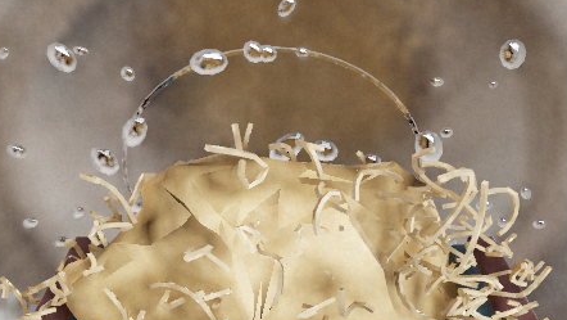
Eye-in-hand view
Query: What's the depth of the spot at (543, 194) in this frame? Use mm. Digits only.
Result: 145
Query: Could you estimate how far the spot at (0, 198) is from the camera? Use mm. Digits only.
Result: 147
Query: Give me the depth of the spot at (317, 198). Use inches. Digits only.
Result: 3.3
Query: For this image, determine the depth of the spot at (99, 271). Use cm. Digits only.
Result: 9.2
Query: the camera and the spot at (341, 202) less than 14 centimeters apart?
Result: yes
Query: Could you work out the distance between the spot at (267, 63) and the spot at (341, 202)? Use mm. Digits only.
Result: 50
